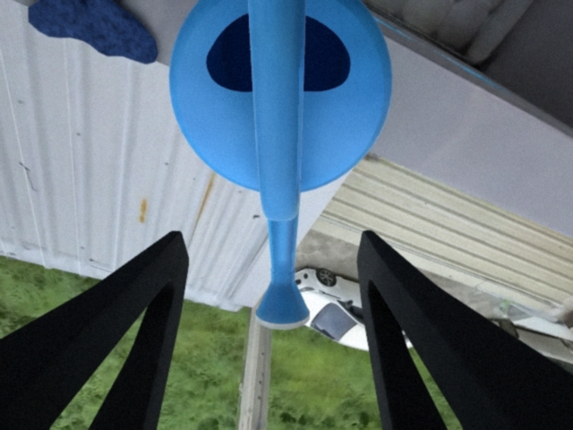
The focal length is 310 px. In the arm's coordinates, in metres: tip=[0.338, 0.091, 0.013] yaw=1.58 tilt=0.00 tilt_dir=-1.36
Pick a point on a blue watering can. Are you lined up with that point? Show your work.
Blue watering can: pixel (249, 120)
Spot straight below the gripper: (277, 158)
Offset right in the image ≈ -0.017 m
Offset up in the image ≈ -0.002 m
Image right, in the arm's axes = (cos(yaw), sin(yaw)) = (cos(1.58), sin(1.58)) = (-0.009, 1.000)
Image up, in the arm's axes = (-sin(yaw), cos(yaw)) = (-1.000, -0.009)
Move = offset right * image right + offset up * image up = -0.017 * (-0.009, 1.000) + (-0.002) * (-1.000, -0.009) = (0.002, -0.017) m
Target = tip + move = (0.338, 0.091) + (0.002, -0.017) = (0.340, 0.074) m
Length of the move = sqrt(0.002^2 + (-0.017)^2) = 0.017 m
Lined up (within 0.02 m)? 0.017 < 0.02, so yes
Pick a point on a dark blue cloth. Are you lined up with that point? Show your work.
Dark blue cloth: pixel (54, 19)
Spot straight below the gripper: (277, 158)
Offset right in the image ≈ -0.189 m
Offset up in the image ≈ 0.029 m
Image right, in the arm's axes = (cos(yaw), sin(yaw)) = (cos(1.58), sin(1.58)) = (-0.009, 1.000)
Image up, in the arm's axes = (-sin(yaw), cos(yaw)) = (-1.000, -0.009)
Move = offset right * image right + offset up * image up = -0.189 * (-0.009, 1.000) + 0.029 * (-1.000, -0.009) = (-0.027, -0.189) m
Target = tip + move = (0.338, 0.091) + (-0.027, -0.189) = (0.311, -0.098) m
Length of the move = sqrt((-0.027)^2 + (-0.189)^2) = 0.191 m
Lined up (within 0.02 m)? 0.191 >= 0.02, so no
